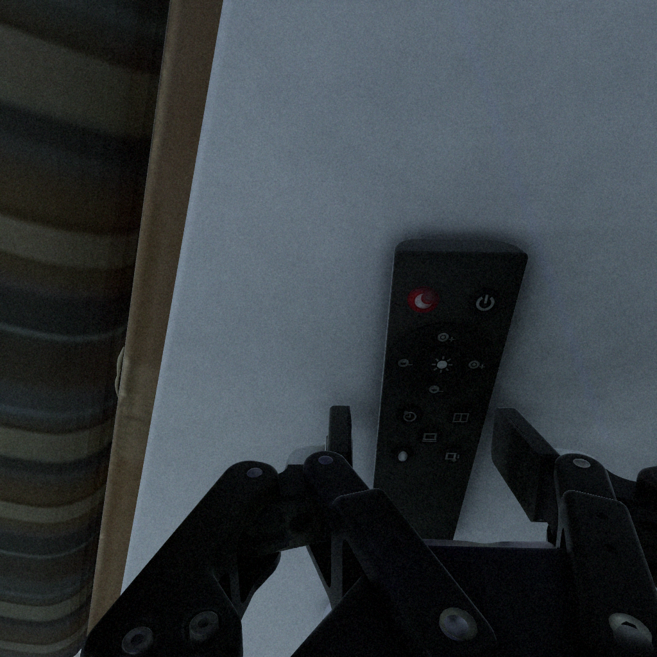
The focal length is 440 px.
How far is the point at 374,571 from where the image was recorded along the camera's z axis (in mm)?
78

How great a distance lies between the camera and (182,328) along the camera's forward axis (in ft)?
0.519

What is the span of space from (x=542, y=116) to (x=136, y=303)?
170 mm

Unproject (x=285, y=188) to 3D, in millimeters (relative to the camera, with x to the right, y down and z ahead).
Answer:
(-13, -41, 131)

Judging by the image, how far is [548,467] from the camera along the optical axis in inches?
4.93

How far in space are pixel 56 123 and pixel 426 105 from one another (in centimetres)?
14.3

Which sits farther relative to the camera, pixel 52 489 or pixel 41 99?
pixel 52 489

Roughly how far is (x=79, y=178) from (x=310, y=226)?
0.113 metres

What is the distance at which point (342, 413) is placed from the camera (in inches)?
6.00

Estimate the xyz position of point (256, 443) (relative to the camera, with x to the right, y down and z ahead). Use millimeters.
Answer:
(-30, 49, 188)

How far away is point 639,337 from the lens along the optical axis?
15.5 centimetres

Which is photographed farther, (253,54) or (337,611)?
(253,54)

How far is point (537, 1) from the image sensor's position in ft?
0.347

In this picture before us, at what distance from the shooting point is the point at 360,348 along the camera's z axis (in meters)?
0.161

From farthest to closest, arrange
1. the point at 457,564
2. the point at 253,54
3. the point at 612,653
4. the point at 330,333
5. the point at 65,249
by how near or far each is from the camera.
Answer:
the point at 65,249 > the point at 330,333 > the point at 253,54 > the point at 457,564 > the point at 612,653

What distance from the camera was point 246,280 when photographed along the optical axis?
14.7cm

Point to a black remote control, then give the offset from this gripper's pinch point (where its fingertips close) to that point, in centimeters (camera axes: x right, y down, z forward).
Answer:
(466, 292), offset (0.7, -4.8, -3.7)

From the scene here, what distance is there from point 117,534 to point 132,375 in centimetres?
13.7
